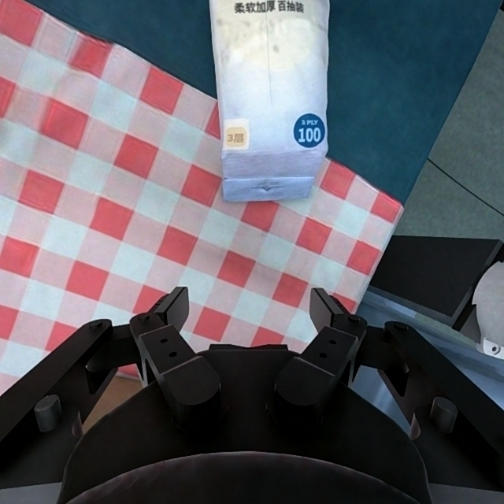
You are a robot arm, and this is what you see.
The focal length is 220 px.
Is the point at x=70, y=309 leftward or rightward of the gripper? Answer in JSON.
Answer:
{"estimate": "left"}
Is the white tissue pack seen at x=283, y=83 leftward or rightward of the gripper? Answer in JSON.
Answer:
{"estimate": "right"}
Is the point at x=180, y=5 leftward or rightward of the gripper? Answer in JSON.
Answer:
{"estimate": "left"}
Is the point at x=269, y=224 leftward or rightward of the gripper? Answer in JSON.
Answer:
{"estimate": "right"}
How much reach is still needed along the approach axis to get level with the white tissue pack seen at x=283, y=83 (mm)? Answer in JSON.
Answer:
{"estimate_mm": 63}
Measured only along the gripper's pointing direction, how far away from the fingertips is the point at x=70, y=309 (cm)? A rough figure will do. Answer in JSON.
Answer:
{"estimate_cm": 10}
